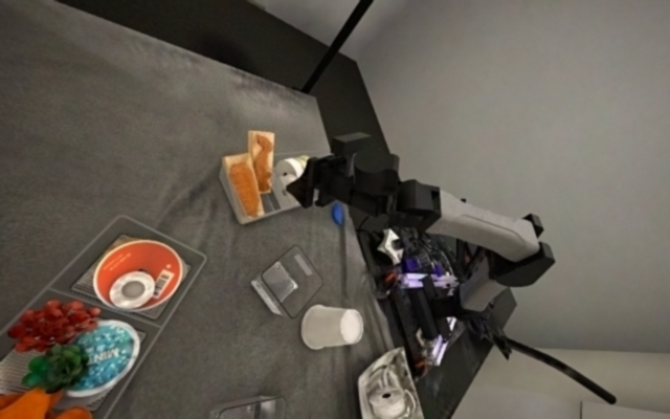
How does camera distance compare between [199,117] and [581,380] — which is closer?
[199,117]

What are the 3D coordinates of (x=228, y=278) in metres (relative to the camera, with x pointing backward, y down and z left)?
(-0.455, 0.130, 0.201)

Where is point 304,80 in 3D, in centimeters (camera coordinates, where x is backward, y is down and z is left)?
(-208.5, -112.0, 26.8)

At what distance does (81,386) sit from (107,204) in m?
0.24

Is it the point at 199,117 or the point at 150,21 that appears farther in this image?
the point at 150,21

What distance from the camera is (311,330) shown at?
19.38 inches

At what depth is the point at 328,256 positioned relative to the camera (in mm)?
631

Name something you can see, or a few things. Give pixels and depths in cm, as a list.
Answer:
- light blue round tub (120,343): 30.7 cm
- red rosette (57,327): 26.8 cm
- green rosette (57,367): 26.3 cm
- white cup (316,325): 48.6 cm

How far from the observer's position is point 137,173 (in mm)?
422

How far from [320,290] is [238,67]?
1.70m

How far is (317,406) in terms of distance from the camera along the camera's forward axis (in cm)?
48.0

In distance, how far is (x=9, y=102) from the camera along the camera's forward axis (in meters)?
0.35

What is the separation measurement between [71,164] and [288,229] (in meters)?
0.38

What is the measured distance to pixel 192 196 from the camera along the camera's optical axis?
466mm

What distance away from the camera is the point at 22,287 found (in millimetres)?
300

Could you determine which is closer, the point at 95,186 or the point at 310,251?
the point at 95,186

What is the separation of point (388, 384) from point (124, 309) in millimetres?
583

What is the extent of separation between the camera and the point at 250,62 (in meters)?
1.74
